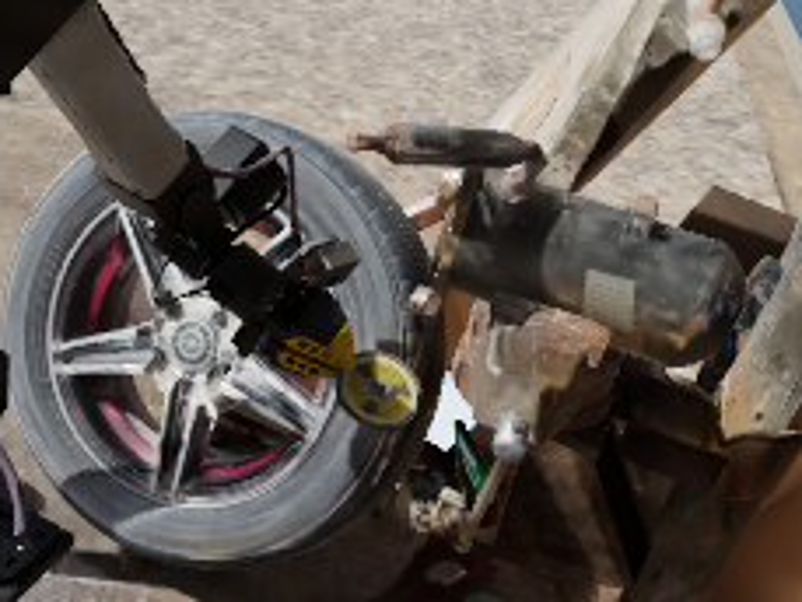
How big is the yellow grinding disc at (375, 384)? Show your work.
Real size ≈ 8.1 cm
Endpoints: (360, 353), (398, 429)
Size in pixels = √((398 - 360)² + (429 - 353)²) = 85 px
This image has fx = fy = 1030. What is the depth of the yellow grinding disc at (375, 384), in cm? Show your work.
Distance = focal length · real size / size in pixels = 1030 · 8.1 / 85 = 98.2 cm
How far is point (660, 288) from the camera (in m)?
0.81
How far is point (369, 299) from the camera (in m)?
1.09
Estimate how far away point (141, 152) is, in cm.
76.1
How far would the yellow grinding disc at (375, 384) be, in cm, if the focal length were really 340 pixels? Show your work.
Distance = focal length · real size / size in pixels = 340 · 8.1 / 85 = 32.4 cm
